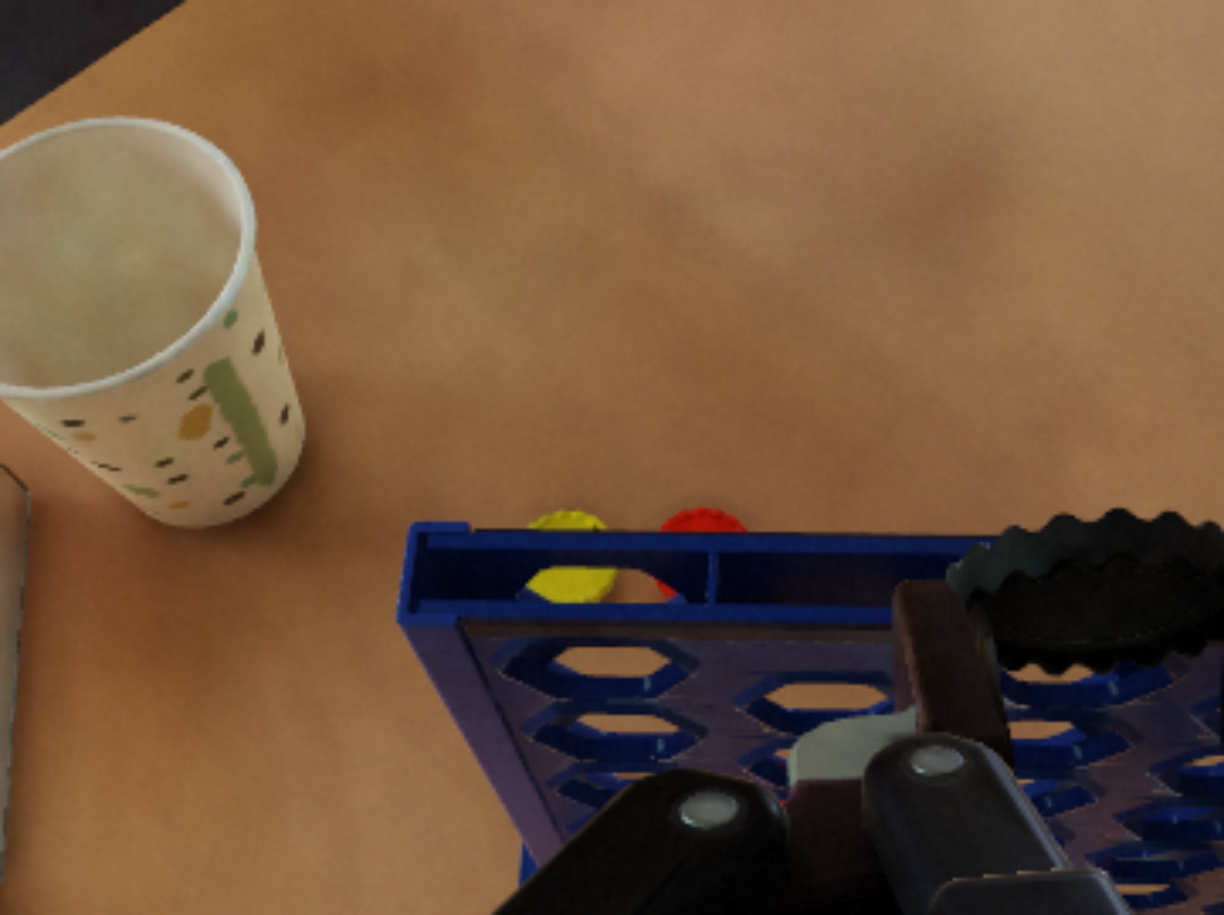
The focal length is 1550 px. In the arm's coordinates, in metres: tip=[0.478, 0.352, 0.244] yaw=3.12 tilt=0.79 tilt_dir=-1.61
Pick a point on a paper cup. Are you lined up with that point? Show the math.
Paper cup: pixel (123, 221)
Going straight down, the gripper lands: below the image
Error right in the image ≈ -0.221 m
Error up in the image ≈ 0.213 m
Image right, in the arm's axes = (cos(yaw), sin(yaw)) = (cos(3.12), sin(3.12)) = (-1.000, 0.022)
Image up, in the arm's axes = (-sin(yaw), cos(yaw)) = (-0.022, -1.000)
Move = error right × image right + error up × image up = -0.221 × (-1.000, 0.022) + 0.213 × (-0.022, -1.000) = (0.216, -0.218) m
Goal = tip + move = (0.478, 0.352) + (0.216, -0.218) = (0.694, 0.134) m
Distance to move = √(0.216² + (-0.218)²) = 0.307 m
Lined up (within 0.02 m)? 0.307 ≥ 0.02, so no
